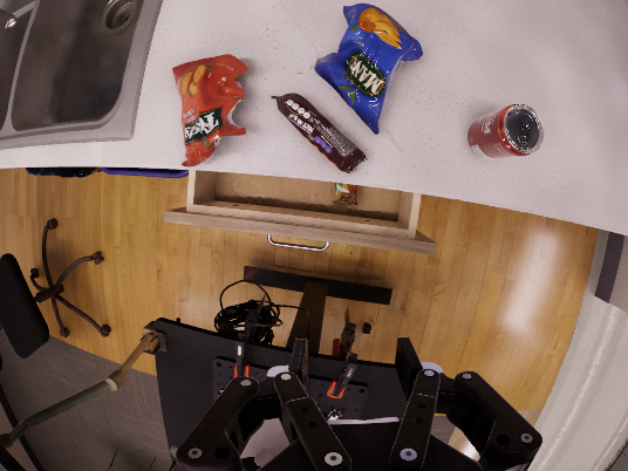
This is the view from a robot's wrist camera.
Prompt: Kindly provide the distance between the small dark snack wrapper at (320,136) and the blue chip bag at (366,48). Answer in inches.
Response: 4.7 in

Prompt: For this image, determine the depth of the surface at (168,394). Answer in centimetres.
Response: 59.5 cm

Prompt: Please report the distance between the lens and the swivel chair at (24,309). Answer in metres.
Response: 0.948 m

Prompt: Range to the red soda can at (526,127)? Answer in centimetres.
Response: 26.1 cm

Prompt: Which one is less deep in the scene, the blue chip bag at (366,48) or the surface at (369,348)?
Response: the blue chip bag at (366,48)

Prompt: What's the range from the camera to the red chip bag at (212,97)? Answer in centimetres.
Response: 33.6 cm

